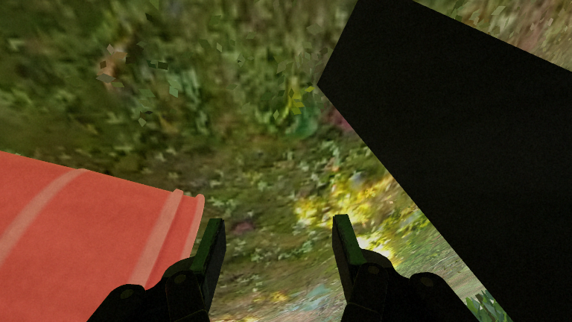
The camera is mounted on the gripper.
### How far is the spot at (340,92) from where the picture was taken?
Close to 13.4 inches.

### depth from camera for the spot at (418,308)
I'd estimate 4.0 inches.

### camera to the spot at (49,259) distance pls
The spot at (49,259) sits about 10.2 inches away.

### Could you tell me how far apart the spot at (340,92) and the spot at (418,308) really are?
11.0 inches or so.

